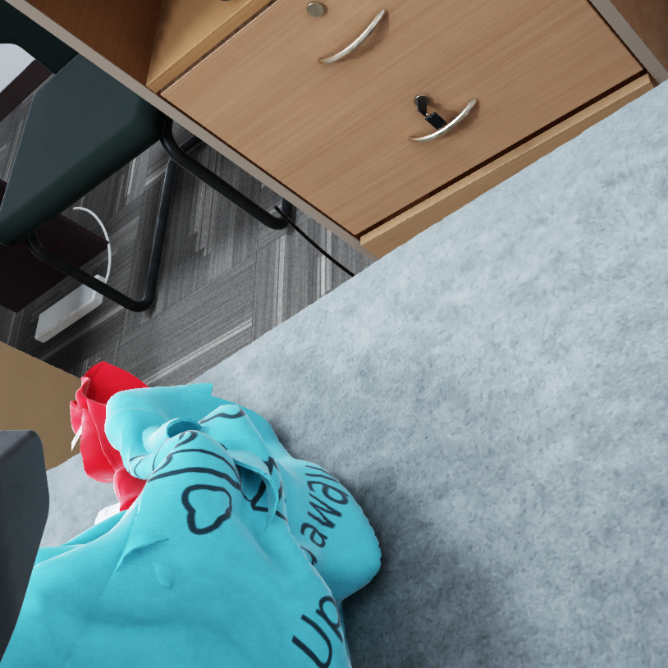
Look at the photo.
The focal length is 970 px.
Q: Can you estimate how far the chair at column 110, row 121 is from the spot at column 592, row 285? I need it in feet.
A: about 5.4 feet
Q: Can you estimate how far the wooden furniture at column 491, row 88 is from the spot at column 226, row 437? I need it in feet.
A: about 3.1 feet
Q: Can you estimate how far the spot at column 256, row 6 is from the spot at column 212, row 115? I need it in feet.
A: about 0.6 feet
